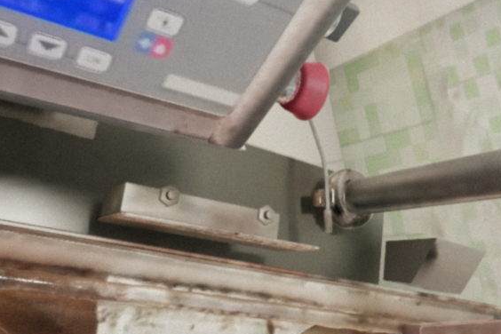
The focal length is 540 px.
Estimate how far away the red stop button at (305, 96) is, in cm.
32.4
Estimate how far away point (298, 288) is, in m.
0.522
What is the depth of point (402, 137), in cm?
176.4
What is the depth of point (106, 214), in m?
0.430
